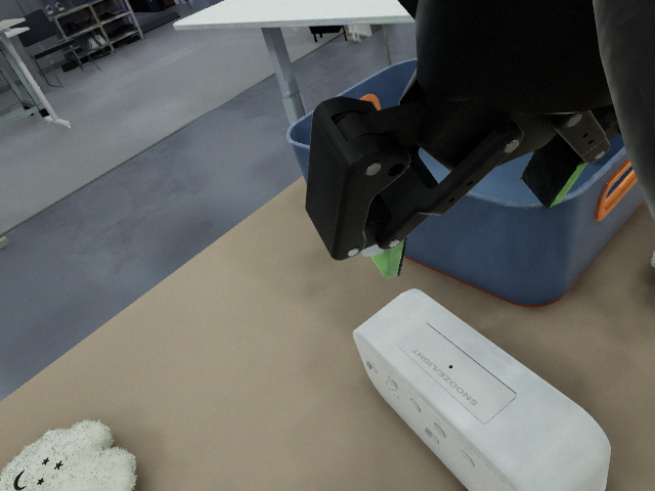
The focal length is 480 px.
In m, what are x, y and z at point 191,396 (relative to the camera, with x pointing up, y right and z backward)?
(-0.112, -0.100, -0.357)

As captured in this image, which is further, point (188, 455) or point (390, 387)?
point (188, 455)

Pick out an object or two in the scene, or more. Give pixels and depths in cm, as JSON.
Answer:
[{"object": "white digital clock", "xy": [439, 361], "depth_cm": 24.5}]

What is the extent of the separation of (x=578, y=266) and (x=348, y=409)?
189 millimetres

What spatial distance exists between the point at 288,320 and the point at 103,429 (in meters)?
0.151

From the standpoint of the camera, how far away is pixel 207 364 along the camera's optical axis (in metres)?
0.379

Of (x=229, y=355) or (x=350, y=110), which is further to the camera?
(x=229, y=355)

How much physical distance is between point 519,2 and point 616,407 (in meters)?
0.253

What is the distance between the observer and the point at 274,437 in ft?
1.028

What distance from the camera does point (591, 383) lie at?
28.9 cm

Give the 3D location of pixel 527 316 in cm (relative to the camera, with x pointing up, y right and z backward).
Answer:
(-5.0, 14.0, -33.8)

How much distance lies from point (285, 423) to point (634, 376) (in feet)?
0.708

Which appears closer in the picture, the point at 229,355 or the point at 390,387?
the point at 390,387

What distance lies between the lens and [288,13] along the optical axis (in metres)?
1.433

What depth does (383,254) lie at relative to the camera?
0.216 metres

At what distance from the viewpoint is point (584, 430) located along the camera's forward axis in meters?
0.202

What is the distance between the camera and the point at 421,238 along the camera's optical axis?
381 millimetres

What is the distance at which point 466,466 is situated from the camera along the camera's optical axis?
0.776ft
